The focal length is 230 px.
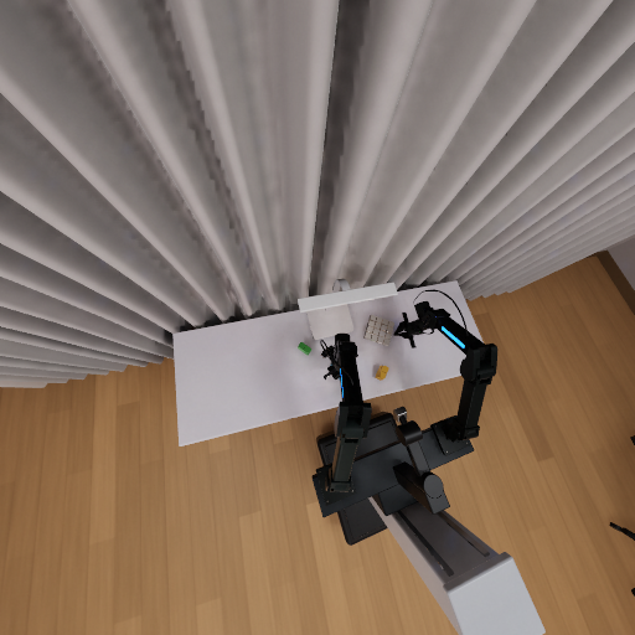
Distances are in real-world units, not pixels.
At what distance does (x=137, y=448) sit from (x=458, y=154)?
7.433ft

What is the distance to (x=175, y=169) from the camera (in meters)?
0.418

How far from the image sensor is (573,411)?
190.8 cm

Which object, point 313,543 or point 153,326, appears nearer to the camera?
point 153,326

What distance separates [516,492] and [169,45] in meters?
2.702

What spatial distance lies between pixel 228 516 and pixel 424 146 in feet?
6.890

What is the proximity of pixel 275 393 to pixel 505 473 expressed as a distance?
1886mm

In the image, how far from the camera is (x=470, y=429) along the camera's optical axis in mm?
830

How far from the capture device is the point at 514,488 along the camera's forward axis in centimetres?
170.2

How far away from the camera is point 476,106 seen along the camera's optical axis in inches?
19.59

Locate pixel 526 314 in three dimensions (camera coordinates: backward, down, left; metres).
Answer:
(-2.143, -0.028, -1.908)

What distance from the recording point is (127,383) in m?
1.702

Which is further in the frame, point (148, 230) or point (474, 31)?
point (148, 230)

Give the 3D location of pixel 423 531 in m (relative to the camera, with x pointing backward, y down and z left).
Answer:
(-0.767, 0.699, -0.346)

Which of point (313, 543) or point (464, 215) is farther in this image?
point (313, 543)

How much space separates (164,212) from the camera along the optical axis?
57.4cm

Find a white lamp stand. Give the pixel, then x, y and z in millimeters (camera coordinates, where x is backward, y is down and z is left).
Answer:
(324, 320), at (-1161, 15, -34)

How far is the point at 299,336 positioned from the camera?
1.145 meters
